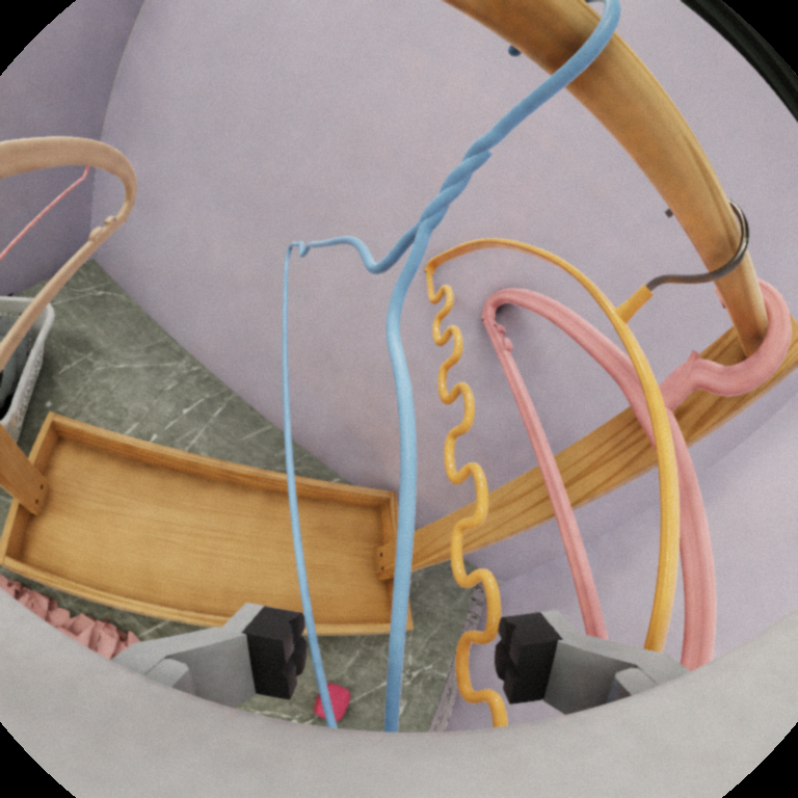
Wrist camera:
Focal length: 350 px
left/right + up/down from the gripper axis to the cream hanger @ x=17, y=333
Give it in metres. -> left by 0.226 metres; up by 0.104 metres
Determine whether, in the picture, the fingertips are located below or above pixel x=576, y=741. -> above
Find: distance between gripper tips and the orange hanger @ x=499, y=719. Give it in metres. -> roughly 0.079 metres
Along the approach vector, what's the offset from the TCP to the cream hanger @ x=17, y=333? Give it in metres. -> roughly 0.030 metres
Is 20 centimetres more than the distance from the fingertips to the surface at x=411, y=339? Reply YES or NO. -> NO
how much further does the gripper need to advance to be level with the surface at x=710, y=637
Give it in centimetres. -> roughly 2.8 centimetres
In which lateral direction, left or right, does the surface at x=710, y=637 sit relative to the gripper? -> right
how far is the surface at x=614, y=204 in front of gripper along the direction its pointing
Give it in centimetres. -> roughly 15.9 centimetres
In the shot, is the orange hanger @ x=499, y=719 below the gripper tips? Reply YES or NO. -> YES
